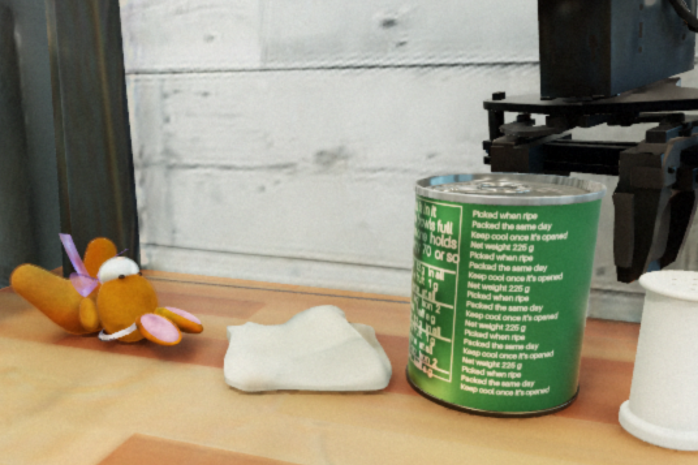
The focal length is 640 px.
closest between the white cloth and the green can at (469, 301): The green can.
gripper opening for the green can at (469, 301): 6.0 cm.
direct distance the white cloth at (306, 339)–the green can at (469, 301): 8.8 cm.
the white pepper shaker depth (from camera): 20.5 cm.
